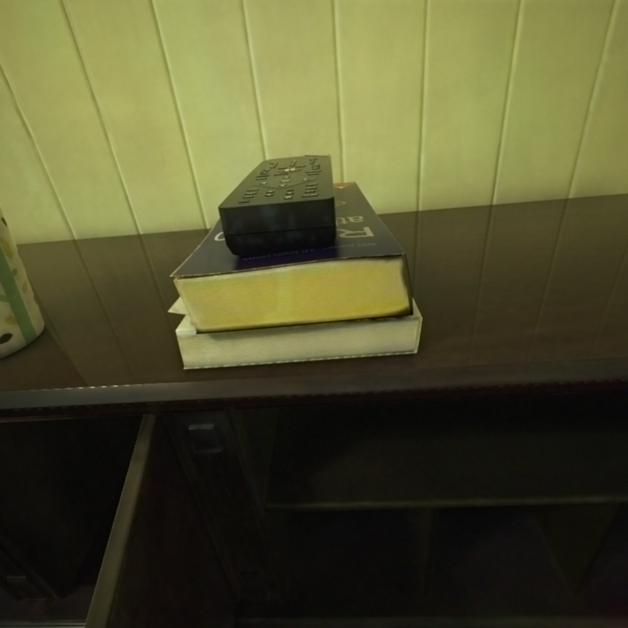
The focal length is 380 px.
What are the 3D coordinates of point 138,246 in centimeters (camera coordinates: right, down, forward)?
(-18.2, -7.0, 39.8)

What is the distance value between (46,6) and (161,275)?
11.04 inches

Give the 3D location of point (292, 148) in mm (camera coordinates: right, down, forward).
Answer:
(-23, -178, 411)

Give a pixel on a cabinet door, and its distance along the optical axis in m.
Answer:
(172, 548), 0.204 m

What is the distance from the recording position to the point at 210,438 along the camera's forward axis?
0.229 meters

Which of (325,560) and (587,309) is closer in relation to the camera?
(587,309)

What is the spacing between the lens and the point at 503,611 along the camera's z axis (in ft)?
1.009

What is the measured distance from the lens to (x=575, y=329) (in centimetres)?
20.8

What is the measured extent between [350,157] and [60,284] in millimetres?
307

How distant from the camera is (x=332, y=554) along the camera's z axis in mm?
357

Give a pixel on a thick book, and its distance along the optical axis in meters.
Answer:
(340,271), 0.176 meters

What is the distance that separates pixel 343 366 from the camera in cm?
19.8

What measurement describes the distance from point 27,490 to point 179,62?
1.338ft

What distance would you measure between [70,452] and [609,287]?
0.459 meters

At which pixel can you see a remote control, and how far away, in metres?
(266,214), 0.177 metres

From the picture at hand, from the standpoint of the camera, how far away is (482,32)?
35.6 centimetres

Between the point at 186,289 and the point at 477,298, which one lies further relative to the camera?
the point at 477,298

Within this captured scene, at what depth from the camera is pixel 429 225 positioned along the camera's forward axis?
37.1 centimetres

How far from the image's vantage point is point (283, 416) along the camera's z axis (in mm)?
336

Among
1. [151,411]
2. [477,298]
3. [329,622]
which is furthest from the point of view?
[329,622]
